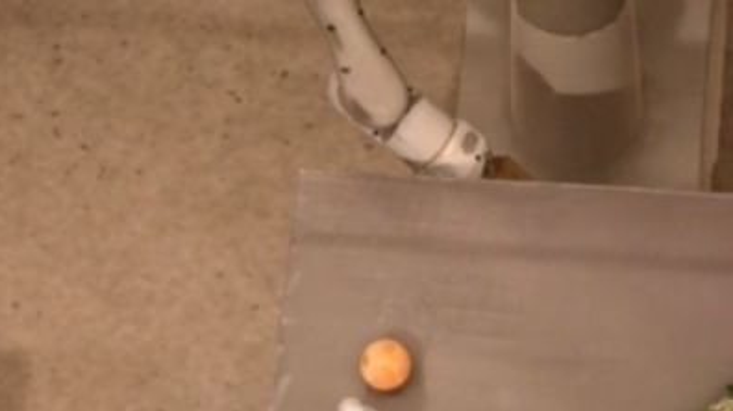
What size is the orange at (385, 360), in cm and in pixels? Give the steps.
Actual size: about 5.9 cm
Edges: (385, 339), (385, 390)
Size in the image = 390 - 339 = 51 px
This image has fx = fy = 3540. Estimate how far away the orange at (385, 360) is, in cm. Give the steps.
Distance = focal length * actual size / size in the image = 3540 * 5.9 / 51 = 409.5 cm
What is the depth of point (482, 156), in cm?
430.5
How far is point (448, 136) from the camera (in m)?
4.293
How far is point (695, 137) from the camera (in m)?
4.863
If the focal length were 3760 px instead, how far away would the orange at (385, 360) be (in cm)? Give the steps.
Distance = focal length * actual size / size in the image = 3760 * 5.9 / 51 = 435.0 cm
